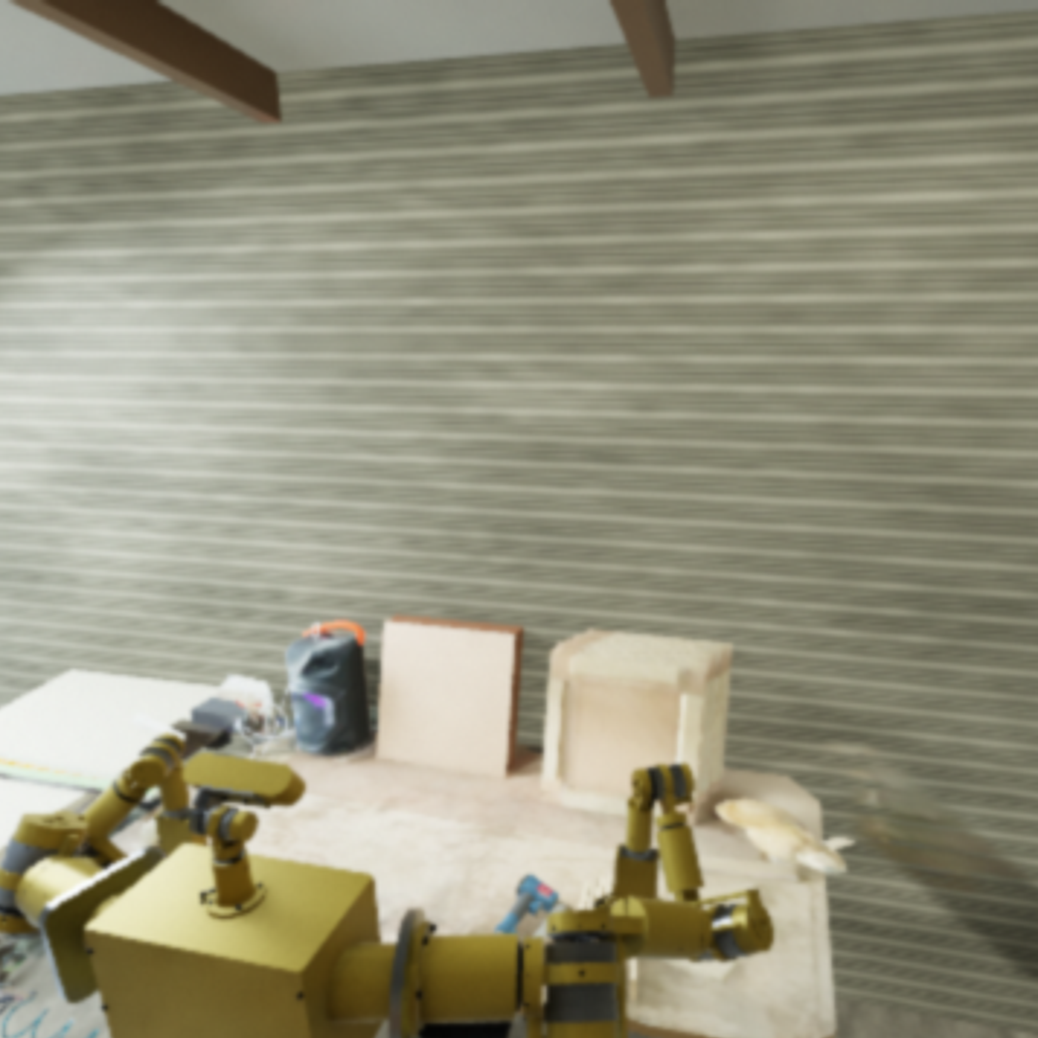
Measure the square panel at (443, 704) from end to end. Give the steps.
True size ≈ 44.9 cm
Endpoints: (438, 767), (451, 628)
Apparent size = √((451 - 438)² + (767 - 628)²) = 140 px
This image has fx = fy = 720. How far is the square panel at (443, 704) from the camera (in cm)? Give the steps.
Depth = focal length · true size / apparent size = 720 · 44.9 / 140 = 230.9 cm
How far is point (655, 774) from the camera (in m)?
1.314
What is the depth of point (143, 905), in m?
0.934
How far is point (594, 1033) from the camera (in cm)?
88.8
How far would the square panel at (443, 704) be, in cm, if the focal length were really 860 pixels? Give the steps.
Depth = focal length · true size / apparent size = 860 · 44.9 / 140 = 275.8 cm
